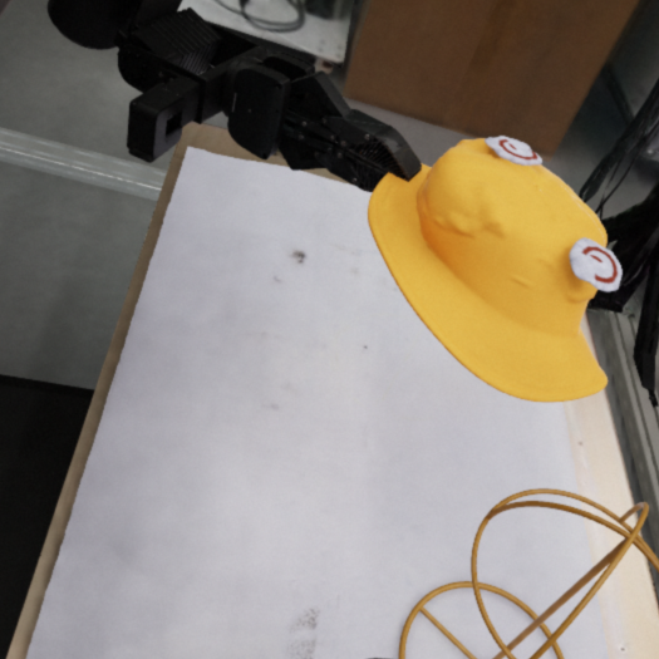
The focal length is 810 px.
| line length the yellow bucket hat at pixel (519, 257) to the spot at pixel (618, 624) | 457 millimetres |
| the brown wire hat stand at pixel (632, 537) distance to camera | 526 millimetres |
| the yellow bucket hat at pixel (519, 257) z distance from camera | 540 millimetres |
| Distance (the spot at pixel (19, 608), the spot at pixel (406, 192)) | 736 millimetres |
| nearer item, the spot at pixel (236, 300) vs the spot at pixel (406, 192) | the spot at pixel (406, 192) |
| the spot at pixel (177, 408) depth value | 809 millimetres |
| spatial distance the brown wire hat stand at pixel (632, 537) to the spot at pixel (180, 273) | 586 millimetres |
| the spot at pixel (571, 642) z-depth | 750 millimetres |
